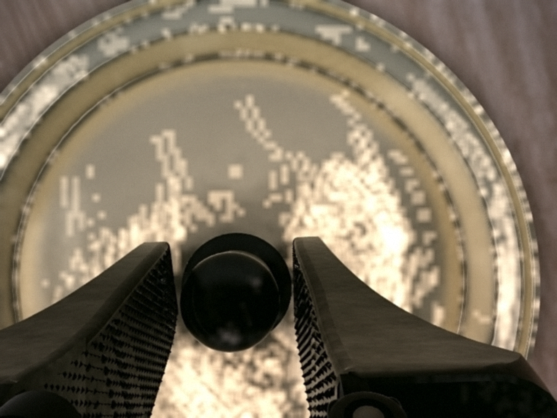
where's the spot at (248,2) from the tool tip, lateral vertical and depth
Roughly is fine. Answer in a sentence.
Move the gripper 0 cm to the right, 6 cm up and 4 cm forward.
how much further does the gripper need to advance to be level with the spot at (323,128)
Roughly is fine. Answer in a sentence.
The spot at (323,128) is 3 cm ahead.
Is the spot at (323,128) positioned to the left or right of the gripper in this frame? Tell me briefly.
From what I can see, right.
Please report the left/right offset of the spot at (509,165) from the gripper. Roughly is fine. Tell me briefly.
Should be 7 cm to the right.
